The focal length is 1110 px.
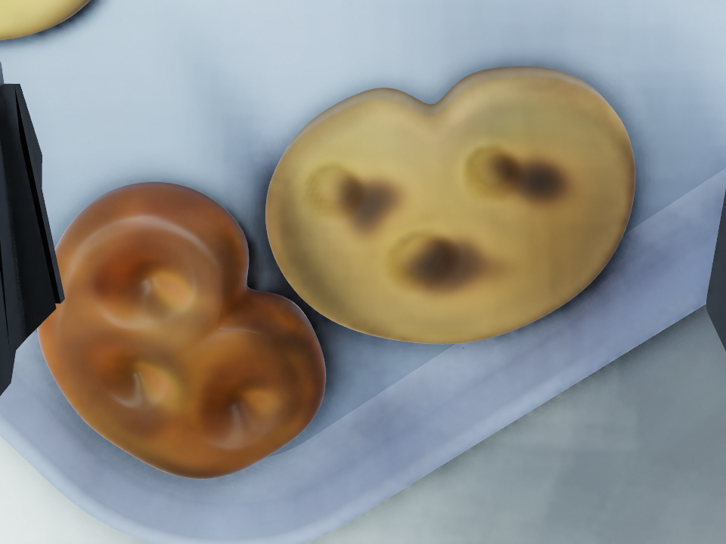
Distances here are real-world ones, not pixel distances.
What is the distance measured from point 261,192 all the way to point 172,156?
0.014m

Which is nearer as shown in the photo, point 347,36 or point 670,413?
point 347,36

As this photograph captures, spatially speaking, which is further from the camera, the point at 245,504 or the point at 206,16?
the point at 245,504

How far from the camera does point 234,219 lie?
15.8 centimetres

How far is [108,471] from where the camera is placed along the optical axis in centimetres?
17.4

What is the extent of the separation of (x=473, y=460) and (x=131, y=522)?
56mm

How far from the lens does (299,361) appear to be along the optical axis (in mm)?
161

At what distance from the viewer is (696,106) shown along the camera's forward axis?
0.494 feet

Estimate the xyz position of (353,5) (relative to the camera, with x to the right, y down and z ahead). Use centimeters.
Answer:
(-0.1, -3.5, 14.6)

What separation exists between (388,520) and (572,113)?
80 millimetres

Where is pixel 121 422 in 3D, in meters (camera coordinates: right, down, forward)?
(-0.036, 0.022, 0.164)

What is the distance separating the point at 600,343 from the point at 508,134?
0.110ft

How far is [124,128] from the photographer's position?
0.155m

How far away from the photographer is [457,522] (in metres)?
0.188

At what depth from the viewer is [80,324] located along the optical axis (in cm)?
15.7

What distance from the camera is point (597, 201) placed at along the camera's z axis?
14.7 cm

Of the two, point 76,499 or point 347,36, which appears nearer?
point 347,36
